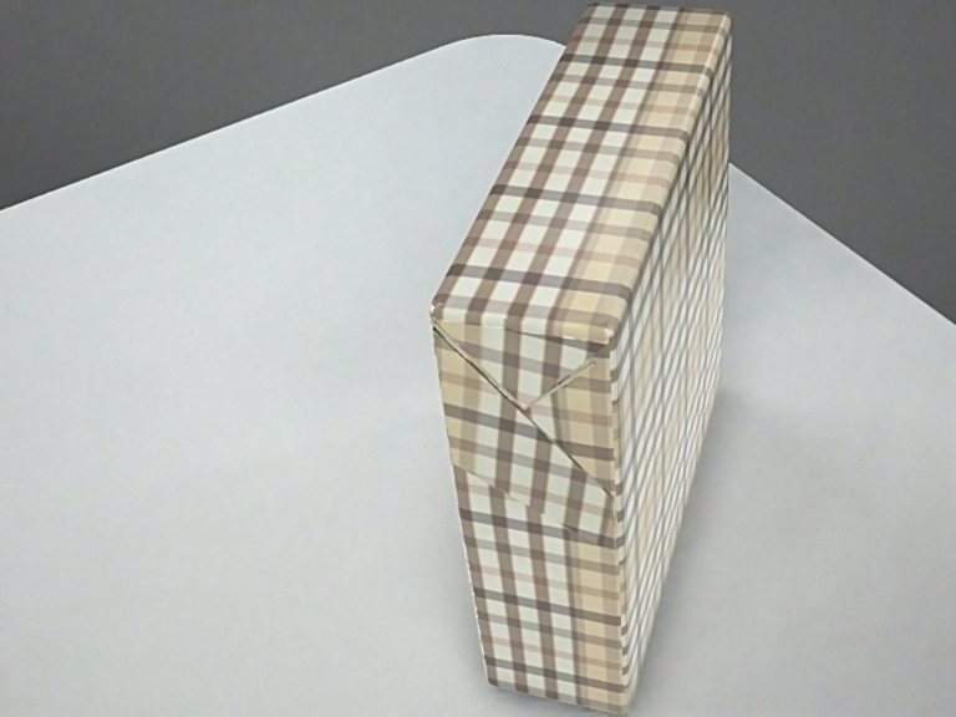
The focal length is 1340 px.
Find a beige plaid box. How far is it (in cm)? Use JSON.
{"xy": [601, 177], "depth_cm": 22.7}
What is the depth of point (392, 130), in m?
0.435
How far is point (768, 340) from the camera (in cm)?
34.4
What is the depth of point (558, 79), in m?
0.252
